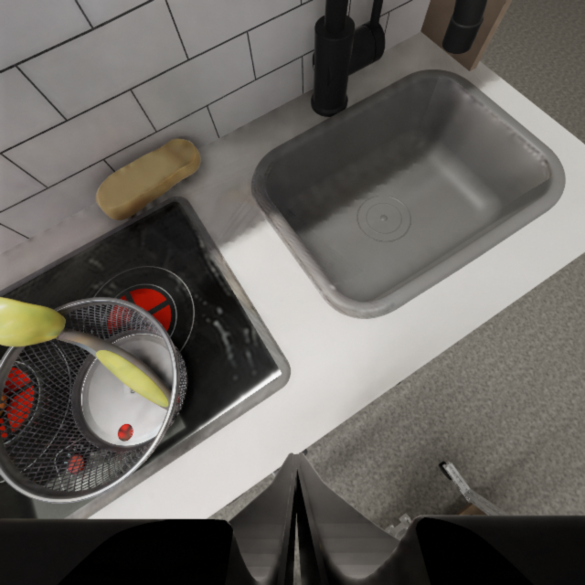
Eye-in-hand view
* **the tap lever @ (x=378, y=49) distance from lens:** 24.9 centimeters
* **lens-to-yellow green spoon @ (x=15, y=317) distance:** 15.3 centimeters
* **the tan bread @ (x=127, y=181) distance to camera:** 24.1 centimeters
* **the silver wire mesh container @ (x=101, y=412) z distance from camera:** 20.4 centimeters
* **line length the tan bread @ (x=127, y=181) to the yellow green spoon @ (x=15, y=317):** 13.9 centimeters
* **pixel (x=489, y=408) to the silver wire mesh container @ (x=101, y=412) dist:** 95.5 centimeters
